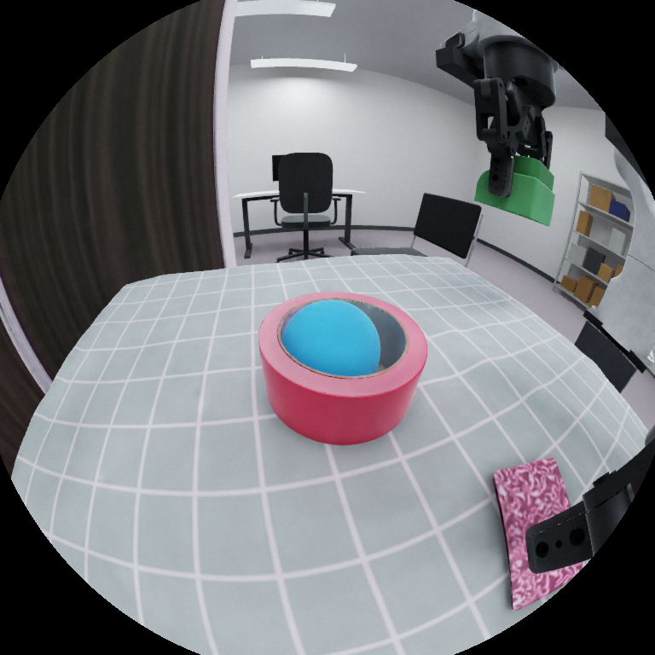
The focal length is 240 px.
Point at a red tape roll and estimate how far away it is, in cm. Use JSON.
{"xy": [309, 408], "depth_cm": 11.0}
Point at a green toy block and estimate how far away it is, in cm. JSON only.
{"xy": [536, 205], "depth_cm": 13.1}
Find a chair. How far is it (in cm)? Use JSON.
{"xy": [432, 220], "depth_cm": 116.7}
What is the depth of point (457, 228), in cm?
100.7
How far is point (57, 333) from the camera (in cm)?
23.4
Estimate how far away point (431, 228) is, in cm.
118.8
